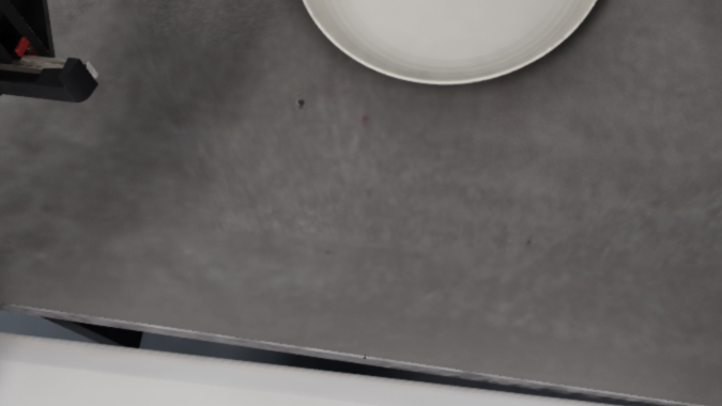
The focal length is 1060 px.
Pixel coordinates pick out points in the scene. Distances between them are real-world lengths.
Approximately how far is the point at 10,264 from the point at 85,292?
0.172 ft

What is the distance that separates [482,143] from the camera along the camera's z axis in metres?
0.635

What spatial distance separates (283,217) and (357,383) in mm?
110

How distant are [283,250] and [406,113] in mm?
112

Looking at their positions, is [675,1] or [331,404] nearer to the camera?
[331,404]

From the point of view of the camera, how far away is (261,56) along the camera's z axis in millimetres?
677

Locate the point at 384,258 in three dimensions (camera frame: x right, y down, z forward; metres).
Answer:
(0.014, 0.032, 0.623)

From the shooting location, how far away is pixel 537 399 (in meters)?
0.584

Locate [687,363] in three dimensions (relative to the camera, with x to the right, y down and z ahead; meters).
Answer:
(0.179, 0.089, 0.576)

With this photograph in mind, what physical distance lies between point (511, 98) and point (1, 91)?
30.7 cm

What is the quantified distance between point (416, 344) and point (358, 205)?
91 millimetres

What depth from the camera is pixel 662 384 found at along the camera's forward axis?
57.5cm

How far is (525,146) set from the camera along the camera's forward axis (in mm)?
630

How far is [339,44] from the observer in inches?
25.10

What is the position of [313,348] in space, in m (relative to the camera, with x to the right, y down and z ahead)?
(-0.027, 0.084, 0.614)

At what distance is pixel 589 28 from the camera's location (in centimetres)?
64.6

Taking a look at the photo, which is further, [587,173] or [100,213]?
[100,213]

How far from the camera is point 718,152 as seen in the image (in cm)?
60.9

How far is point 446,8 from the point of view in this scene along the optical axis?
660 mm

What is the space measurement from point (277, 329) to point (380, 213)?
3.56 inches
